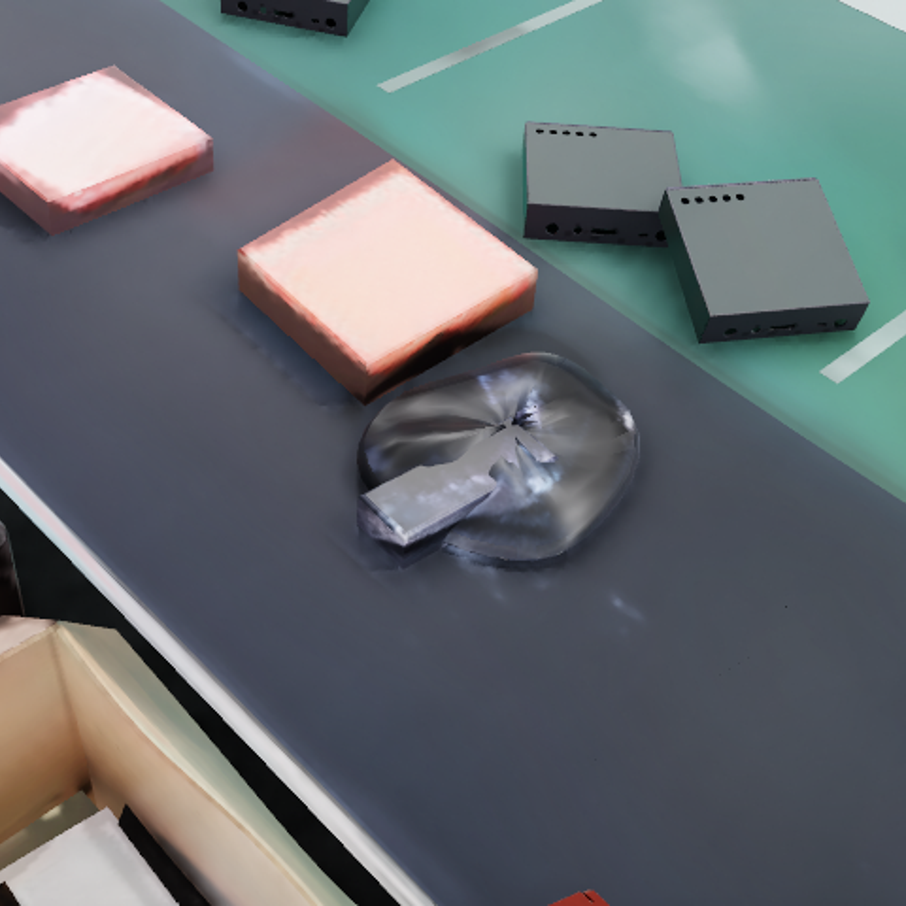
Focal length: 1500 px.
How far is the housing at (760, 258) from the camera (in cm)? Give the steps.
Actual size ≈ 11.2 cm
Edges: (675, 266), (848, 251)
Apparent size = √((848 − 675)² + (266 − 251)²) = 174 px
Distance = focal length × actual size ÷ apparent size = 1500 × 11.2 ÷ 174 = 96.6 cm
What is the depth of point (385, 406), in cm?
87.1
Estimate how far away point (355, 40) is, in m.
1.198
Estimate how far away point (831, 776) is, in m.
0.720
